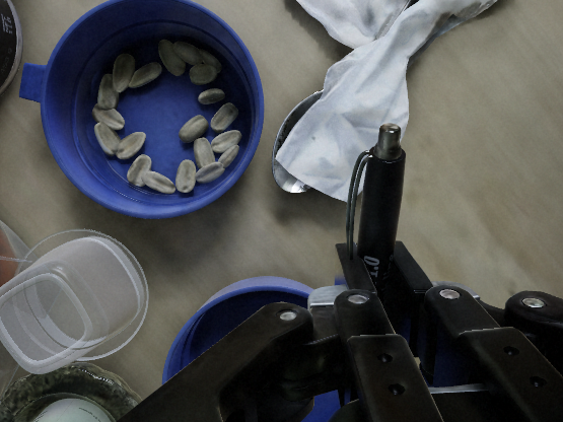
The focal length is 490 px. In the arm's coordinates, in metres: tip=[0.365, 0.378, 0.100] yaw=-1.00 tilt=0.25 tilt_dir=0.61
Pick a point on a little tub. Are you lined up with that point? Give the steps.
Little tub: pixel (50, 324)
Where the gripper would land: (325, 228)
Offset right in the picture ≈ -0.138 m
Offset up in the picture ≈ -0.032 m
Picture right, in the arm's axes = (cos(yaw), sin(yaw)) = (cos(-1.00), sin(-1.00)) = (0.540, -0.841)
Picture up, in the arm's axes = (-sin(yaw), cos(yaw)) = (0.841, 0.540)
Move = offset right × picture right + offset up × picture up = -0.138 × (0.540, -0.841) + (-0.032) × (0.841, 0.540) = (-0.101, 0.099) m
New position = tip + move = (0.365, 0.378) + (-0.101, 0.099) = (0.264, 0.477) m
Distance to move = √((-0.101)² + 0.099²) = 0.141 m
Lined up (within 0.02 m)? 0.141 ≥ 0.02, so no
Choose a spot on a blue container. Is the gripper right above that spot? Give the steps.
Blue container: pixel (89, 41)
Where the gripper would land: (325, 228)
Offset right in the picture ≈ -0.121 m
Offset up in the picture ≈ 0.105 m
Picture right, in the arm's axes = (cos(yaw), sin(yaw)) = (cos(-1.00), sin(-1.00)) = (0.540, -0.841)
Picture up, in the arm's axes = (-sin(yaw), cos(yaw)) = (0.841, 0.540)
Move = offset right × picture right + offset up × picture up = -0.121 × (0.540, -0.841) + 0.105 × (0.841, 0.540) = (0.023, 0.158) m
New position = tip + move = (0.365, 0.378) + (0.023, 0.158) = (0.388, 0.536) m
Distance to move = √(0.023² + 0.158²) = 0.160 m
Lined up (within 0.02 m)? 0.160 ≥ 0.02, so no
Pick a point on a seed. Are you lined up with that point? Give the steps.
Seed: pixel (152, 70)
Where the gripper would land: (325, 228)
Offset right in the picture ≈ -0.095 m
Offset up in the picture ≈ 0.093 m
Picture right, in the arm's axes = (cos(yaw), sin(yaw)) = (cos(-1.00), sin(-1.00)) = (0.540, -0.841)
Picture up, in the arm's axes = (-sin(yaw), cos(yaw)) = (0.841, 0.540)
Move = offset right × picture right + offset up × picture up = -0.095 × (0.540, -0.841) + 0.093 × (0.841, 0.540) = (0.027, 0.130) m
New position = tip + move = (0.365, 0.378) + (0.027, 0.130) = (0.392, 0.508) m
Distance to move = √(0.027² + 0.130²) = 0.133 m
Lined up (within 0.02 m)? 0.133 ≥ 0.02, so no
